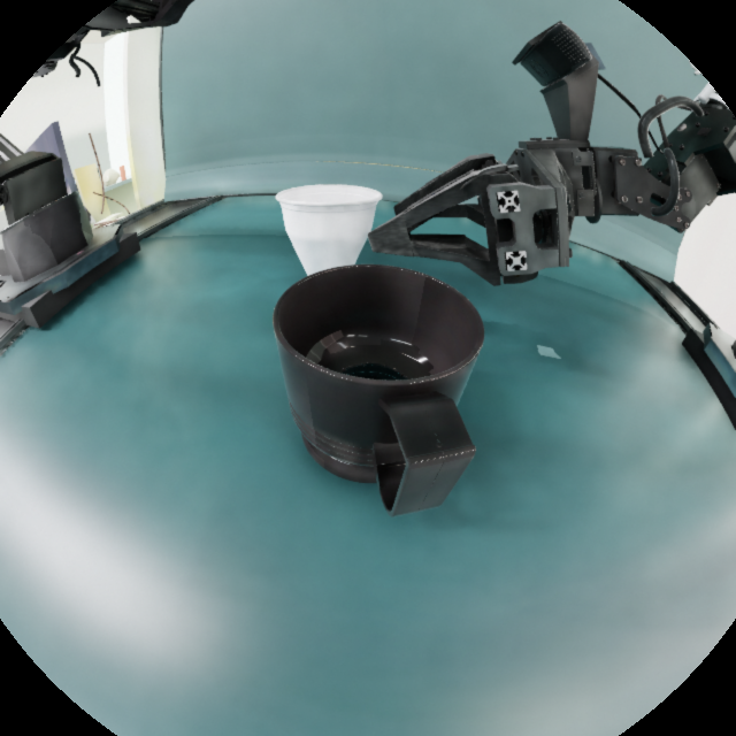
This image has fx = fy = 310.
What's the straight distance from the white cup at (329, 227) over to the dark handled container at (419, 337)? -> Just about 0.103 m.
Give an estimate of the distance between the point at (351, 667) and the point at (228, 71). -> Somewhere around 0.790 m.
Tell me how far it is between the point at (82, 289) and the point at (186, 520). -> Roughly 0.329 m.
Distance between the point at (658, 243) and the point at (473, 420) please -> About 0.685 m.
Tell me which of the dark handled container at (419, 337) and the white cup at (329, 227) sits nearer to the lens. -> It looks like the dark handled container is nearer.
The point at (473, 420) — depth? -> 0.157 m or so.
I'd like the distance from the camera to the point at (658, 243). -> The depth is 0.406 m.
